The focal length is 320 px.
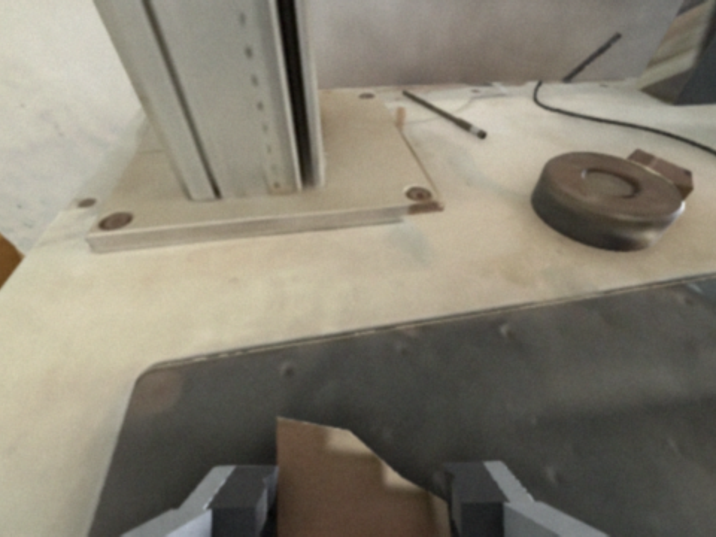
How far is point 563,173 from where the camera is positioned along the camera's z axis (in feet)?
0.565

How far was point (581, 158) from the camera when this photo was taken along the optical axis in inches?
7.24

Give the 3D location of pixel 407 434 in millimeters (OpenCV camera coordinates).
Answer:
(16, 51, 97)

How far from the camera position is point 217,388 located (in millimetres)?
108

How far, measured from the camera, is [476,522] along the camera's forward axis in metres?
0.060

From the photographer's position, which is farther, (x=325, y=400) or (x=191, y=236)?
(x=191, y=236)

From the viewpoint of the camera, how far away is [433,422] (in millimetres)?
100

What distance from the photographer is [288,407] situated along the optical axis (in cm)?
10.4

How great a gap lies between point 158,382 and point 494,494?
0.105m

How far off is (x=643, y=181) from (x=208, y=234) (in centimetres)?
23.4

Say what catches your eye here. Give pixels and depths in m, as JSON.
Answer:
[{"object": "round brown disc", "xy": [610, 217], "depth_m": 0.149}, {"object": "thin dark rod", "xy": [430, 106], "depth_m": 0.283}]

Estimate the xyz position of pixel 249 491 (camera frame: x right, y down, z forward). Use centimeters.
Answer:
(-2.2, 4.5, 6.6)

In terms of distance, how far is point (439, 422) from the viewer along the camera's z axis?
0.327ft

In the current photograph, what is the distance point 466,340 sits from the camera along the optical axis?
11.9 cm

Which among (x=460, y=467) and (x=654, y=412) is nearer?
(x=460, y=467)

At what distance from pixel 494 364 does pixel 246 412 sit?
8.5 cm

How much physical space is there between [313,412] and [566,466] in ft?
0.251

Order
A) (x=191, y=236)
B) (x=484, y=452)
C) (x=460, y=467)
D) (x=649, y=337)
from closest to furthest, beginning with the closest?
(x=460, y=467) < (x=484, y=452) < (x=649, y=337) < (x=191, y=236)
